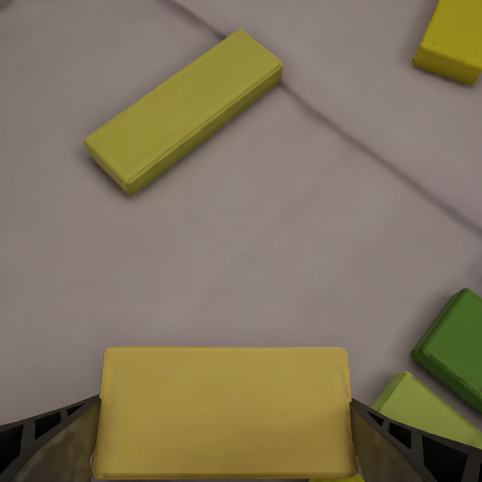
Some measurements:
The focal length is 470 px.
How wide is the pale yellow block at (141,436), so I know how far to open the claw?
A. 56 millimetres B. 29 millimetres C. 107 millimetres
B.
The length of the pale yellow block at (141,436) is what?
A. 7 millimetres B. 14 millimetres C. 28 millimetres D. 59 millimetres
D.
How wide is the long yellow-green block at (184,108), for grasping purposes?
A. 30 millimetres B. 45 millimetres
A.
